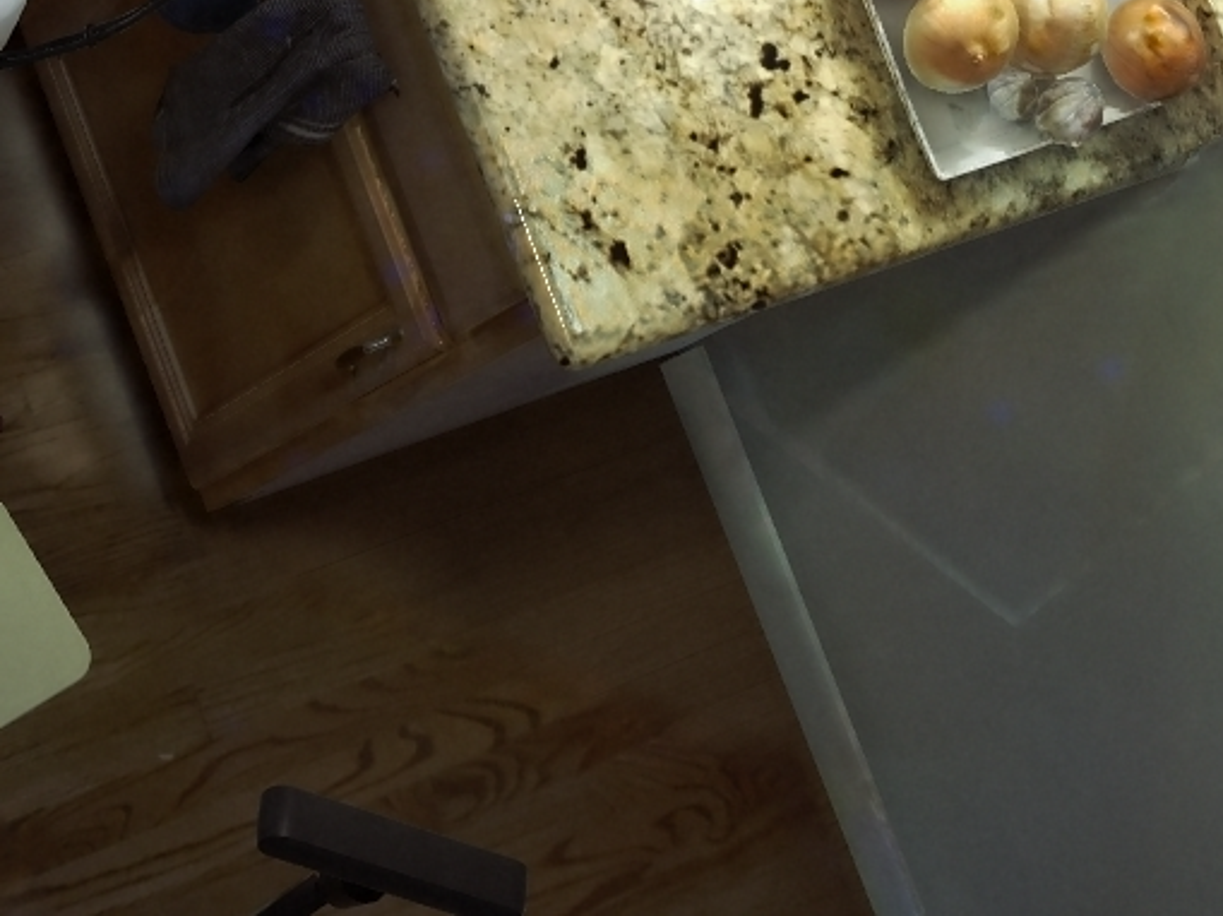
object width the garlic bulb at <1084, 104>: 0.05 m
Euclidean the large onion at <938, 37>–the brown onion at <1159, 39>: 0.21 m
